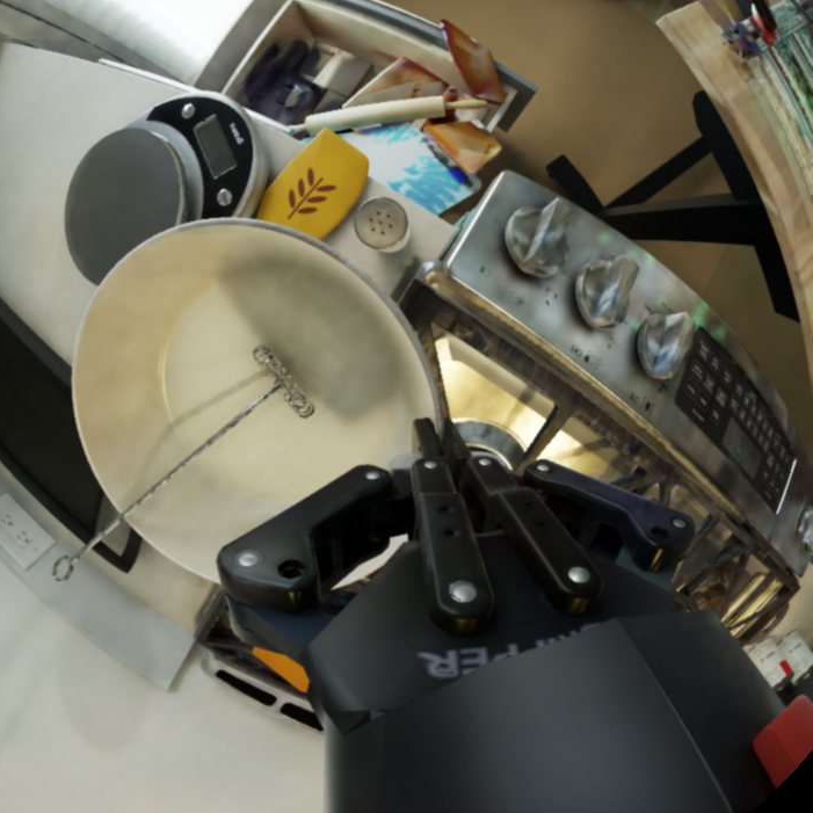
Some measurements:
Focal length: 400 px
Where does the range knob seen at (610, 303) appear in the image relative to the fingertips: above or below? The range knob seen at (610, 303) appears above the fingertips in the image.
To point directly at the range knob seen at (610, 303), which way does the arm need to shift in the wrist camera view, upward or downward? Move up in the image.
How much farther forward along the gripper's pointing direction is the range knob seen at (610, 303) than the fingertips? Approx. 8.7 cm.
